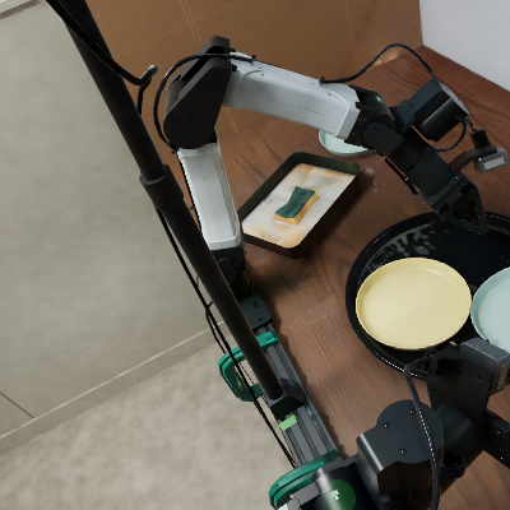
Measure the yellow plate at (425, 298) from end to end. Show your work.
True size ~ 18.7 cm
Endpoints: (355, 304), (471, 304)
Apparent size = 471 - 355 = 116 px
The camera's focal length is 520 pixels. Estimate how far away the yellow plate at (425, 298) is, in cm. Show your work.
Distance = focal length * true size / apparent size = 520 * 18.7 / 116 = 83.8 cm
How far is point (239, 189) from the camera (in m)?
1.217
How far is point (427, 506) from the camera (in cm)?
48.4
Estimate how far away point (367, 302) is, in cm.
89.4
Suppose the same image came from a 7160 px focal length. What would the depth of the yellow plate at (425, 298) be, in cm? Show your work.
Distance = focal length * true size / apparent size = 7160 * 18.7 / 116 = 1154.2 cm
